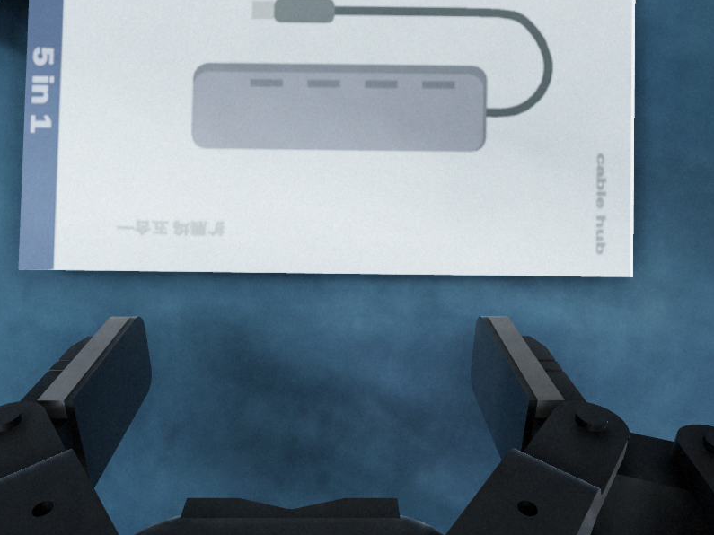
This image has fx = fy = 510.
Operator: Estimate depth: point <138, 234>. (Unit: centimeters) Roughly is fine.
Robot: 15 cm
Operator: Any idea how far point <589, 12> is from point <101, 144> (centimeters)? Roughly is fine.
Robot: 16 cm
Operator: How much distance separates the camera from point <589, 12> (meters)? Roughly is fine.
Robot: 0.16 m
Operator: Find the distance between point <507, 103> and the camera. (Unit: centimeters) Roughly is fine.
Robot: 16 cm
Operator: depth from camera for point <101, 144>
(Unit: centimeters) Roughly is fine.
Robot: 15 cm
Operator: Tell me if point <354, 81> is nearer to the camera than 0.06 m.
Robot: no
